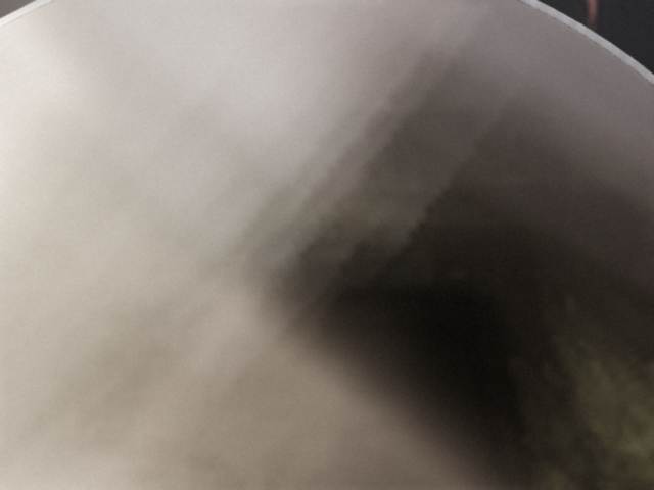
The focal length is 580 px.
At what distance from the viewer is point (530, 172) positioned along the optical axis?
0.04 metres

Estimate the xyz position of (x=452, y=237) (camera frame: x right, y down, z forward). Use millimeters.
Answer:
(9, -1, 40)

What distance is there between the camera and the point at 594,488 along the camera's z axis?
3.6 centimetres

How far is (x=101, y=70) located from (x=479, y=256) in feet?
0.10

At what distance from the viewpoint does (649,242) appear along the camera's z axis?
40 millimetres

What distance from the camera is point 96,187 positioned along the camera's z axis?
42 millimetres

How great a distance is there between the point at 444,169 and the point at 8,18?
36 millimetres

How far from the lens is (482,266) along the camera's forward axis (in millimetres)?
40

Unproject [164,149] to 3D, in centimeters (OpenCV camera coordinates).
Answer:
(-1.2, -0.7, 4.2)

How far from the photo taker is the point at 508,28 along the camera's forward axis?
0.04m

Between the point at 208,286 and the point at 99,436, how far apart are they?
0.01 metres

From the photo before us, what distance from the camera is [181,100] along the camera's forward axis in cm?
4.3

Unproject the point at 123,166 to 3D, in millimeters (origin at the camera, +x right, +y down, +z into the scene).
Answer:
(-15, -6, 42)

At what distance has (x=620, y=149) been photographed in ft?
0.14

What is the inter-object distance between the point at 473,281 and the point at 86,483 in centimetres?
2.9

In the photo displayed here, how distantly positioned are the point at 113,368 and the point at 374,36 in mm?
31

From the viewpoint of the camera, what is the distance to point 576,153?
4.2 cm
